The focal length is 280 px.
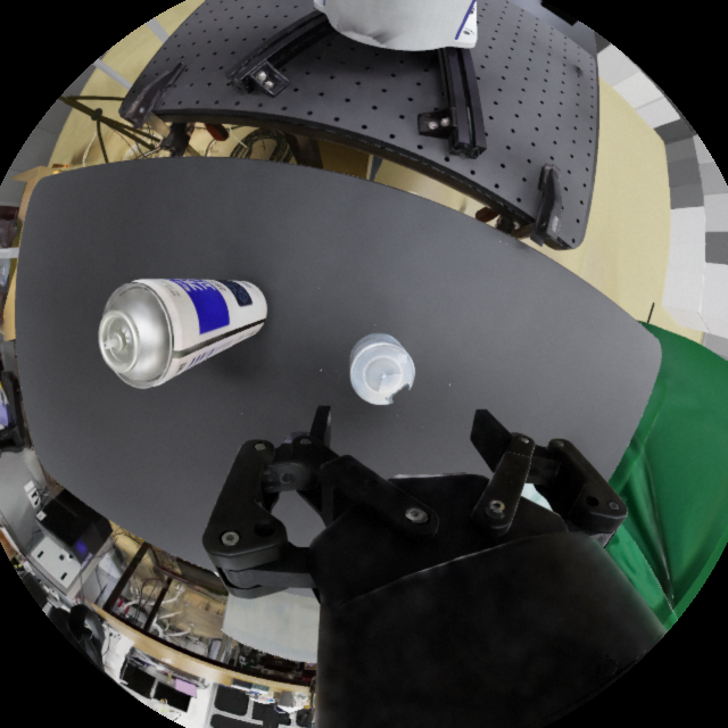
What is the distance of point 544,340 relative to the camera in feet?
0.969

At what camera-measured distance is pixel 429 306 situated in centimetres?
28.1

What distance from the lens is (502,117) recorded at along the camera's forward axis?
0.205m

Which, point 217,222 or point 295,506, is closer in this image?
point 217,222

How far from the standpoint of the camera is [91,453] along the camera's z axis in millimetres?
317

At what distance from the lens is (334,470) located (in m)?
0.086

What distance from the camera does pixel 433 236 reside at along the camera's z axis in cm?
26.1

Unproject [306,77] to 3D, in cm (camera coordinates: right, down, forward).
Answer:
(-6.3, -31.3, 18.6)

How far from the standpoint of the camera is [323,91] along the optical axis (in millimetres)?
193

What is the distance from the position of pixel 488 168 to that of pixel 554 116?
6.62 inches

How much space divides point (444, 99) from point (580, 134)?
0.689ft

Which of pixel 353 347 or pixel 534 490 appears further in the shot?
pixel 534 490

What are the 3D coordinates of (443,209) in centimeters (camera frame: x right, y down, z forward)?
(8.3, -16.1, 25.4)

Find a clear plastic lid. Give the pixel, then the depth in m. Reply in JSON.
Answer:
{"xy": [378, 370], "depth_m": 0.244}

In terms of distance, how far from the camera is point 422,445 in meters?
0.323

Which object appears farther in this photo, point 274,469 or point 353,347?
point 353,347

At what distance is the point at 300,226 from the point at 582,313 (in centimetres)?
36.4

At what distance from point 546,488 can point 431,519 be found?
0.278ft
